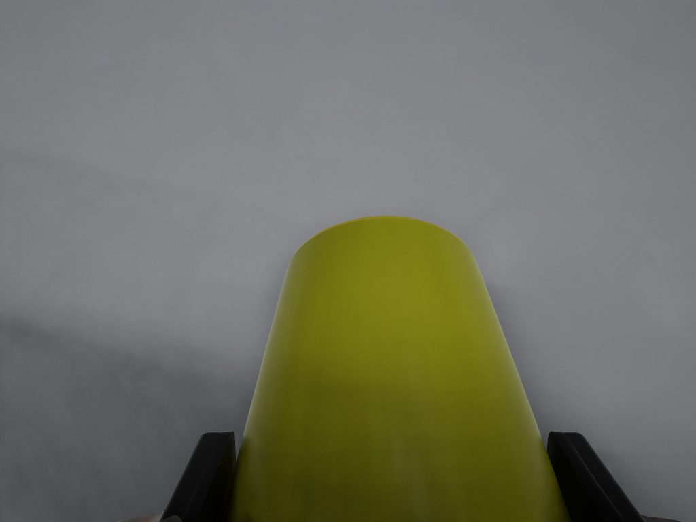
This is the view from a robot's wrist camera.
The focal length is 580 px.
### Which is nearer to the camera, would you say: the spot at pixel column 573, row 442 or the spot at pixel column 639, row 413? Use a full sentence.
Of the spot at pixel column 573, row 442 and the spot at pixel column 639, row 413, the shallower in depth is the spot at pixel column 573, row 442.

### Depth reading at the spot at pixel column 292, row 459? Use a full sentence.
By my estimate, the spot at pixel column 292, row 459 is 0.105 m from the camera.

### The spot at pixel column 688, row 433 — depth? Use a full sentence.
Measured from the camera, the spot at pixel column 688, row 433 is 0.174 m away.

